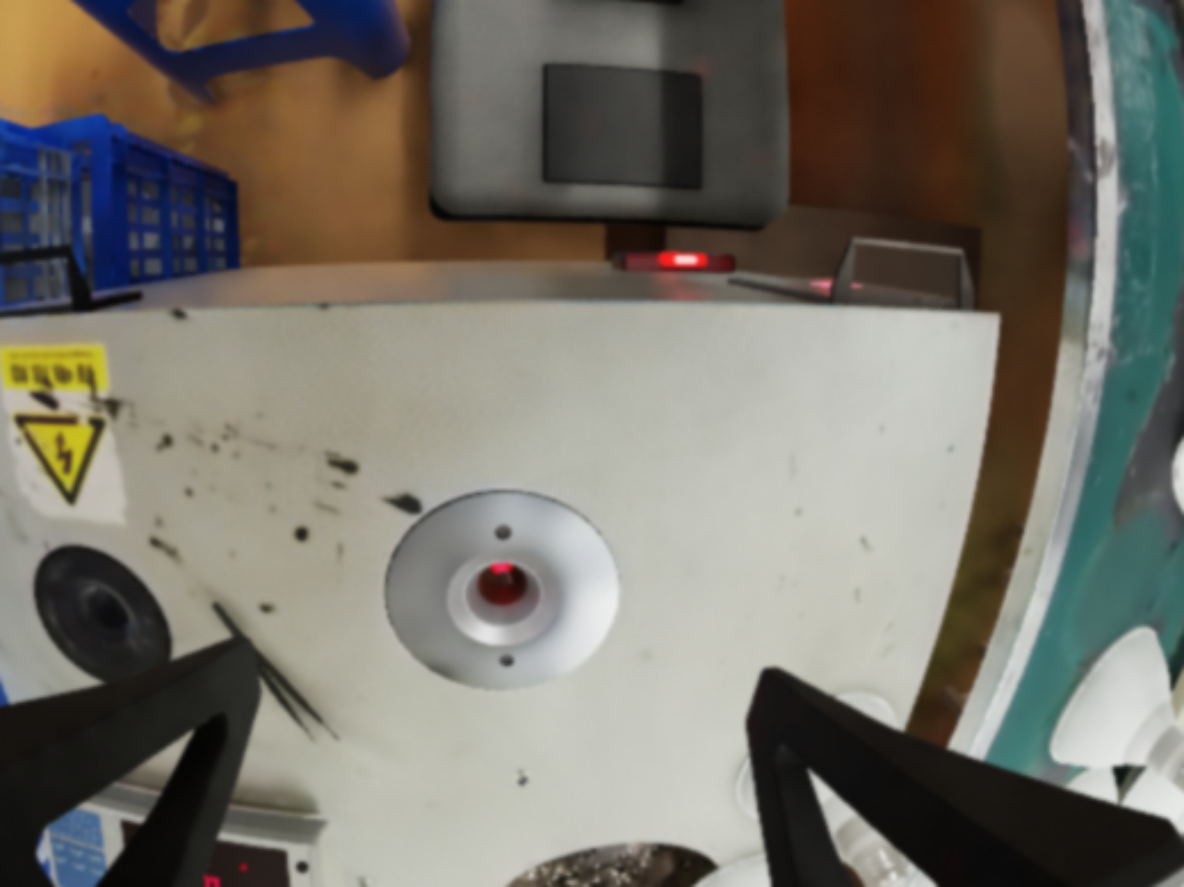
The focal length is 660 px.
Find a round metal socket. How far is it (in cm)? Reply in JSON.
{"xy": [532, 639], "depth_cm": 32.5}
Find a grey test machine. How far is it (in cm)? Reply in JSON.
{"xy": [222, 393], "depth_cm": 29.6}
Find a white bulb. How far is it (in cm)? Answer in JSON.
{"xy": [1096, 717], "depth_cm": 26.8}
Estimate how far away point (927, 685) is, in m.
1.21
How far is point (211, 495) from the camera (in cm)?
30.6
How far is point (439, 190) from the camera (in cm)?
77.2
